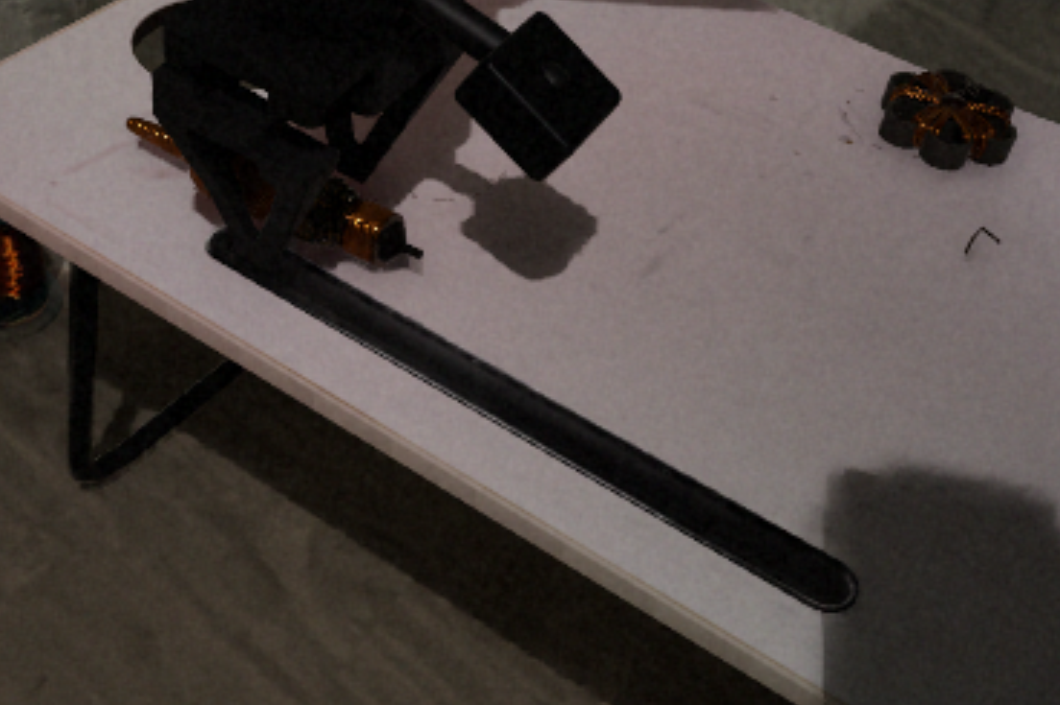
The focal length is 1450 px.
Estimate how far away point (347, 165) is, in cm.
59.7
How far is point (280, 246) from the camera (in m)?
0.54
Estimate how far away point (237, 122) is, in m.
0.49
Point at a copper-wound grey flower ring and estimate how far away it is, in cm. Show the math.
Location: (957, 113)
Endpoints: (882, 119), (1010, 119)
Size in pixels = 1010 − 882 = 128 px
Physical size ≈ 5.9 cm
Depth = focal length × physical size / size in pixels = 1450 × 5.9 / 128 = 66.8 cm
